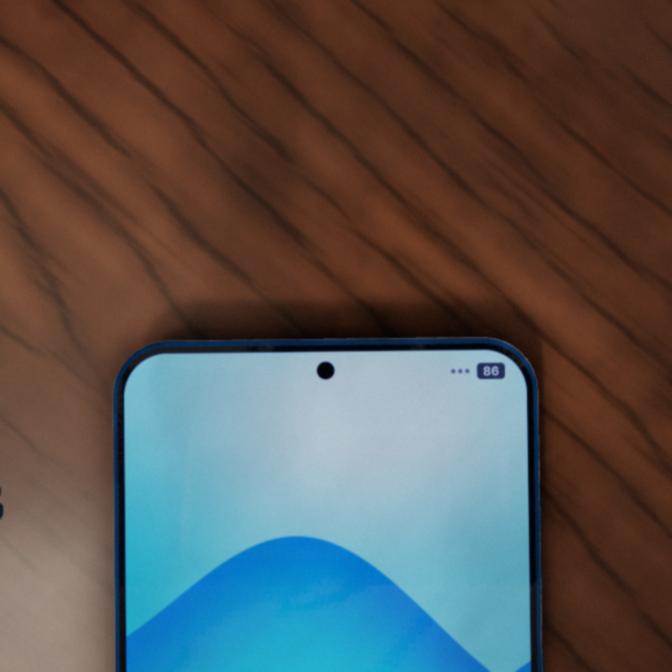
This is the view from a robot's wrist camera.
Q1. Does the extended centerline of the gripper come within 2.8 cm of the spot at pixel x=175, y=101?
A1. No

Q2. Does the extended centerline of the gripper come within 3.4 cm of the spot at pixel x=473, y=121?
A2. No

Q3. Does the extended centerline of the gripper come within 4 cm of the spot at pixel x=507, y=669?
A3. No

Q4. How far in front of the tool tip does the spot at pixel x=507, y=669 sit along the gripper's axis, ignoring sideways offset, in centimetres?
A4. 2.9 cm

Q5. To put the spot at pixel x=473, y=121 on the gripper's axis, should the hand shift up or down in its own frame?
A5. Up

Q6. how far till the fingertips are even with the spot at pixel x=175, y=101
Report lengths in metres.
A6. 0.069 m

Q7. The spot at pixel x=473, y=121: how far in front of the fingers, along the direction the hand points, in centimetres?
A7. 6.8 cm

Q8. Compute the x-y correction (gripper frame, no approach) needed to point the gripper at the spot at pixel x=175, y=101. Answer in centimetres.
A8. 3.6 cm left and 4.8 cm up

